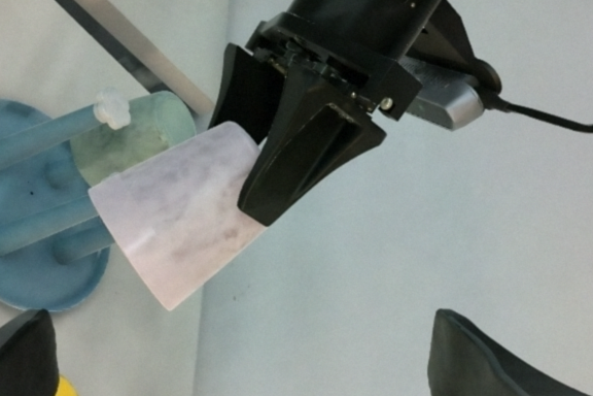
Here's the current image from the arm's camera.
- Left/right offset of the blue cup stand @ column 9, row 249 with respect to the end effector? I need it in cm. Just the number. Use signs: + is right.
= -17.8
- To grab the pink cup @ column 141, row 204, do I steer left or right?
= left
- How far am I from the spot at pixel column 132, row 138, measured at the fingertips? I need it in cm. Just the number.
= 37.0
- Estimate how much forward motion is left before the fingertips draw level with the blue cup stand. I need it in cm. Just the number.
= 30.7
